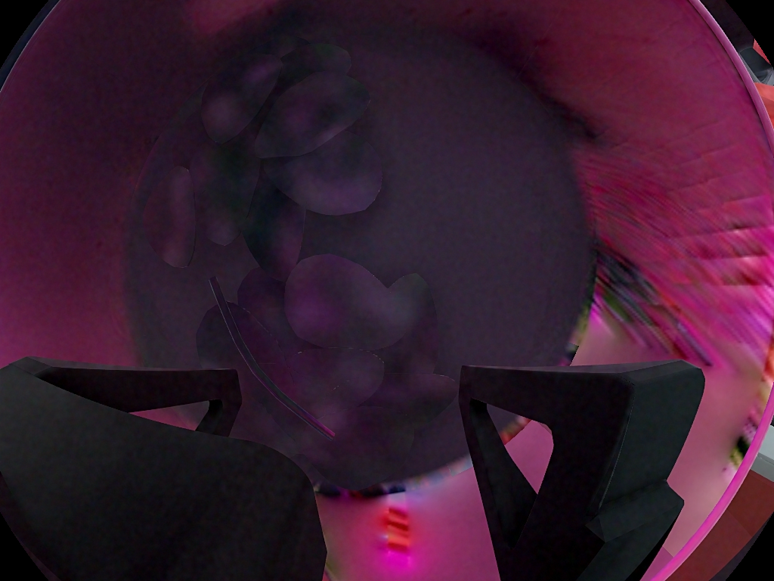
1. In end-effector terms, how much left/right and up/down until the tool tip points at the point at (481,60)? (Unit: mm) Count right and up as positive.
(67, 154)
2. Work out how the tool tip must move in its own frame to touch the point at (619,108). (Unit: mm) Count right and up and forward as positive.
(117, 115, 5)
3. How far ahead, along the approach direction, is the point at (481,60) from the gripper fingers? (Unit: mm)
51
